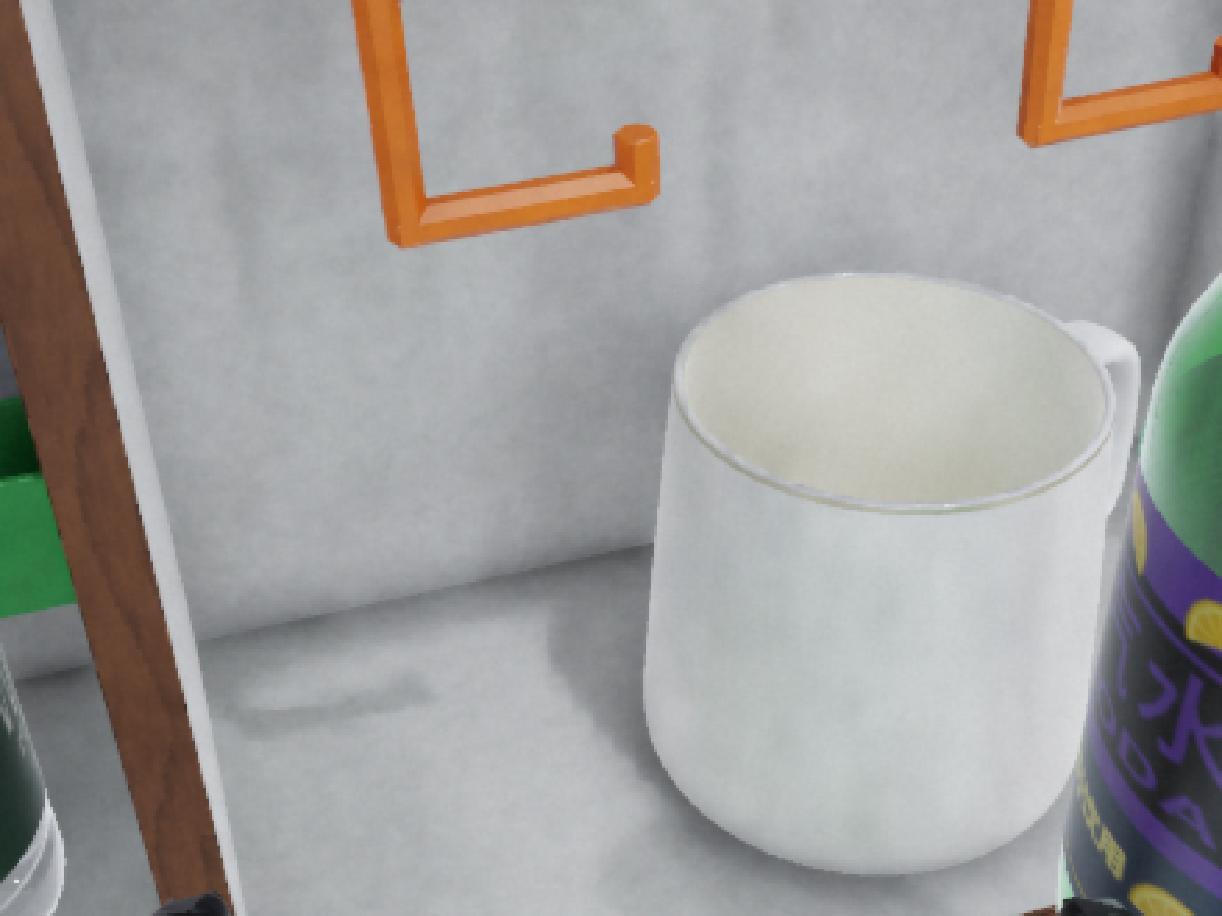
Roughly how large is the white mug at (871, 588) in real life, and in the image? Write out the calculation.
Actual size ~ 12.3 cm
Edge pixels: (825, 871), (924, 276)
Size in pixels = sqrt((924 - 825)**2 + (871 - 276)**2) = 603 px
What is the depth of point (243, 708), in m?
0.37
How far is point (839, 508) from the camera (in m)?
0.28
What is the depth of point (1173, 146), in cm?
40.1
